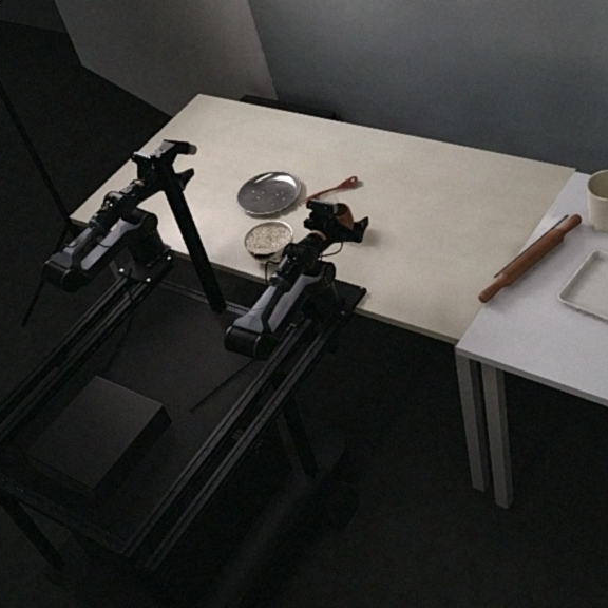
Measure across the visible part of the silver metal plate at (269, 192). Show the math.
True size ~ 19.8 cm
Opposite edges: (237, 203), (300, 182)
Apparent size = sqrt((300 - 237)**2 + (203 - 182)**2) = 66 px
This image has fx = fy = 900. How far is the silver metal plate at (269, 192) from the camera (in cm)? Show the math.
Depth = focal length * true size / apparent size = 900 * 19.8 / 66 = 270.0 cm
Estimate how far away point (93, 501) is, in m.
2.083
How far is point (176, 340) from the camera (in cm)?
239.7
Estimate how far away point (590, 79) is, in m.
2.584
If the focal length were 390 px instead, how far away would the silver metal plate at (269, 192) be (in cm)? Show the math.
Depth = focal length * true size / apparent size = 390 * 19.8 / 66 = 117.0 cm
